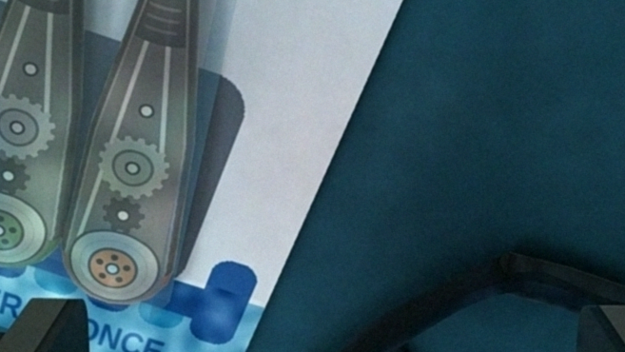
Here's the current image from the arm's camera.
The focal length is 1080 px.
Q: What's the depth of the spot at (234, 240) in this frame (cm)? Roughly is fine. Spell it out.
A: Twenty-five centimetres
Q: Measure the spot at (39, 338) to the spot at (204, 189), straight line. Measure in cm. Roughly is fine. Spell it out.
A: Twelve centimetres
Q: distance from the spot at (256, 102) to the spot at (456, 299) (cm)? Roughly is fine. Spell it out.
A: Six centimetres
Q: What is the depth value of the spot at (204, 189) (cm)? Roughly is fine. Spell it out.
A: Twenty-five centimetres
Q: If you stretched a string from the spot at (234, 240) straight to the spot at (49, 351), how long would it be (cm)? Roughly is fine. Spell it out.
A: Thirteen centimetres
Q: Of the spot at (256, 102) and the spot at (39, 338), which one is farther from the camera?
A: The spot at (256, 102)
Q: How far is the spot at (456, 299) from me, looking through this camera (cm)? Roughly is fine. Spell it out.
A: Twenty-four centimetres
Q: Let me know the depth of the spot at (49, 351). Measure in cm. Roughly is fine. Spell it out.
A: Thirteen centimetres
